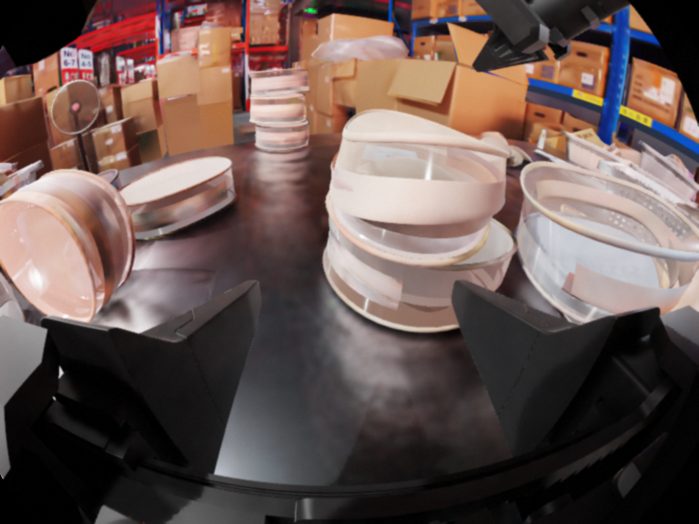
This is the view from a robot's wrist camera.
- Determine whether the oval case at (176, 187) or the round case at (59, 246) is closer to the camera.
- the round case
- Please tell me the depth of the clear pink case at (455, 194) as seen from the camera.
- 12.8 cm
- Tell me how far it is between the spot at pixel (395, 473) and the oval case at (176, 187).
- 33.4 cm
- Work out how far the spot at pixel (430, 443) is from the camera's viewpoint.
- 13.0 cm
- If you stretched a string from the round case at (59, 246) straight to the clear pink case at (455, 194), how long would it be?
- 25.5 cm
- distance camera the spot at pixel (395, 473)
- 11.7 cm
- how far away is the spot at pixel (210, 391) from the camera in this shot
- 6.6 cm
